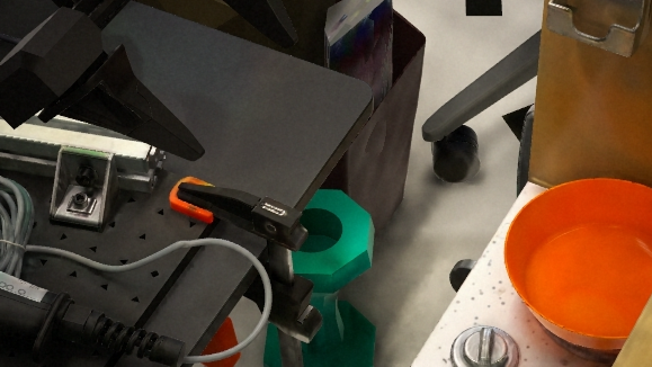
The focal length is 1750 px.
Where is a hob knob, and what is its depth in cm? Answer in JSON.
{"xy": [480, 342], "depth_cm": 134.7}
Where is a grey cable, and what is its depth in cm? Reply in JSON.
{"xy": [23, 220], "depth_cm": 122.3}
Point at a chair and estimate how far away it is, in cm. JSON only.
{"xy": [456, 139], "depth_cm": 219.9}
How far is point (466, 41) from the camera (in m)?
2.403
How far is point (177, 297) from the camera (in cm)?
122.2
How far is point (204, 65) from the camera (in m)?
1.376
